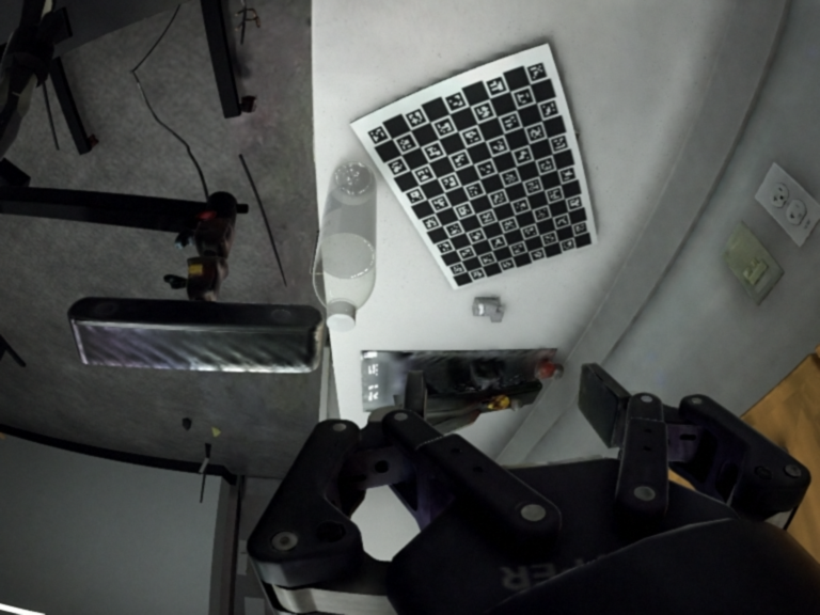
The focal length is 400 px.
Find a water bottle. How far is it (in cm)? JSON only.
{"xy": [355, 236], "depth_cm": 44.0}
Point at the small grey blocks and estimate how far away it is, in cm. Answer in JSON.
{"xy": [483, 309], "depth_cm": 80.6}
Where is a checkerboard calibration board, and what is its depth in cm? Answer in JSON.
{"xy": [525, 178], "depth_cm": 58.7}
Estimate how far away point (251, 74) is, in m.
1.16
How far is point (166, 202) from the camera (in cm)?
29.9
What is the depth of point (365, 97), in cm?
49.7
